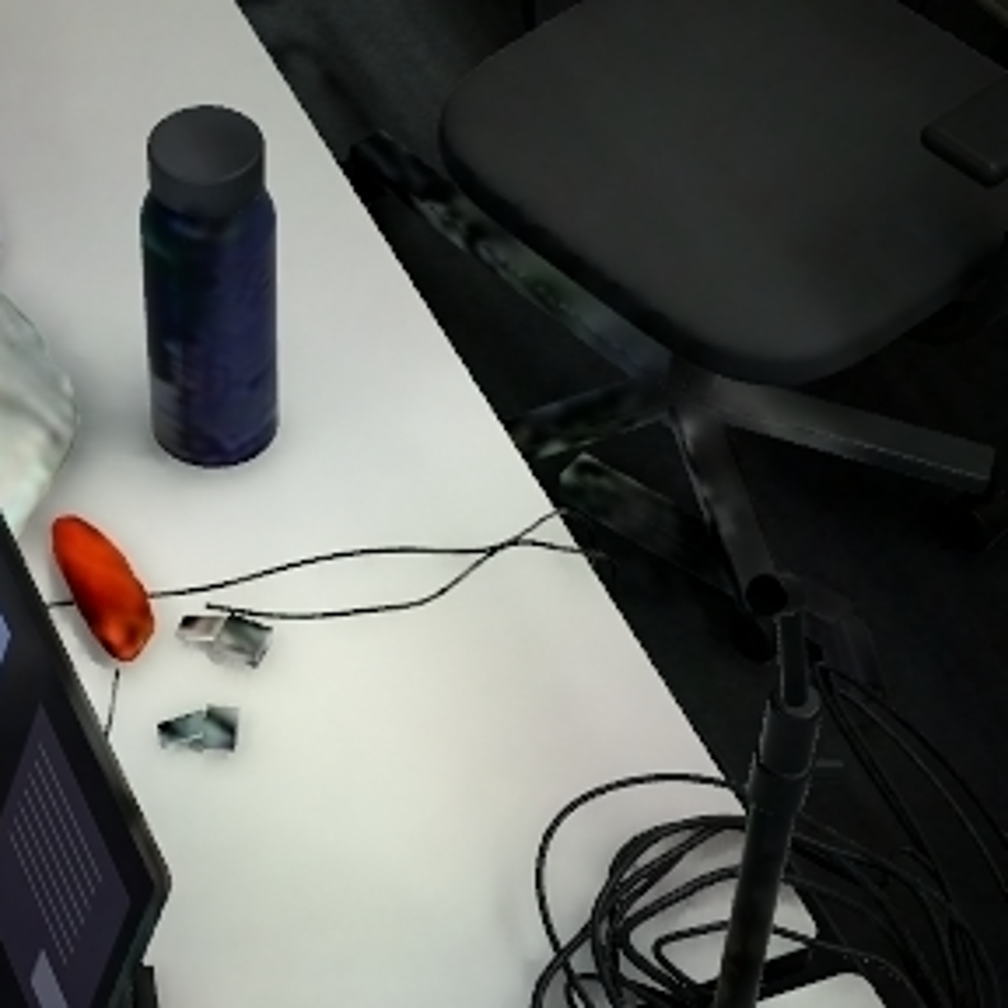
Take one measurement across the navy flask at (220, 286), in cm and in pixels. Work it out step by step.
True span ≈ 9.0 cm
Opposite edges: (144, 288), (276, 285)
Span in pixels = √((276 - 144)² + (288 - 285)²) = 132 px
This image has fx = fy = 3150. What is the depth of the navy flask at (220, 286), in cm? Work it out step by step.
Depth = focal length × true span / span in pixels = 3150 × 9.0 / 132 = 214.8 cm
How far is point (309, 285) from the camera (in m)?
2.372
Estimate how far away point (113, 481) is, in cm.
224.6
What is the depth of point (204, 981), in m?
1.961
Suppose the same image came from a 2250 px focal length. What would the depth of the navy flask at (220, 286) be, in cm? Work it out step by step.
Depth = focal length × true span / span in pixels = 2250 × 9.0 / 132 = 153.4 cm
